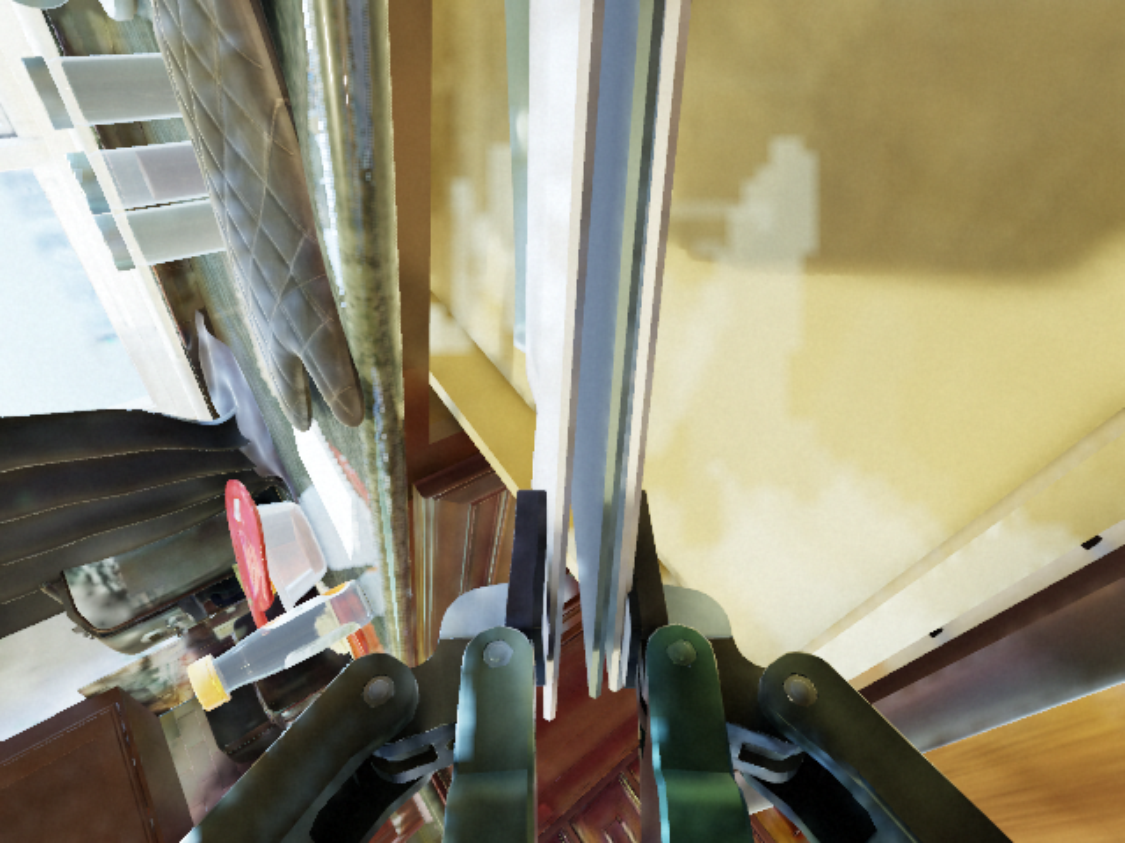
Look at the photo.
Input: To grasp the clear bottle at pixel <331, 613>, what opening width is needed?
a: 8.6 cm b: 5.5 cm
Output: b
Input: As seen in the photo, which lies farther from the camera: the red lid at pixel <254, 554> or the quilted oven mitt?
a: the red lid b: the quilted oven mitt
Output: a
